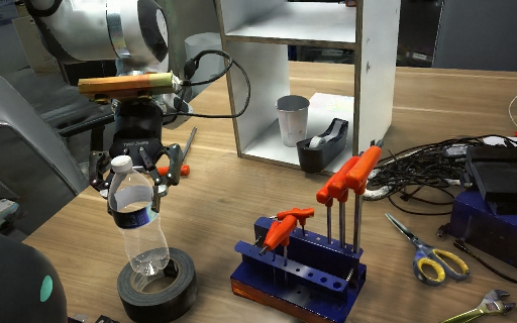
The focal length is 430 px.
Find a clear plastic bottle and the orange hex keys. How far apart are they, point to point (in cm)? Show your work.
Clear plastic bottle: at (129, 184), depth ≈ 59.4 cm
Orange hex keys: at (360, 167), depth ≈ 57.5 cm
Gap in the image plane ≈ 31.7 cm
Depth gap = 59.4 - 57.5 = 1.9 cm
Total distance = √(gap in the image plane² + depth gap²) = √(31.7² + 1.9²) = 31.8 cm
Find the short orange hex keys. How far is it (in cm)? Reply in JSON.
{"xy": [283, 235], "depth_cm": 61.2}
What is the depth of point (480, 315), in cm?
63.5
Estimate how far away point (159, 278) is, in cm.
76.7
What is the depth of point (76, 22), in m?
0.617
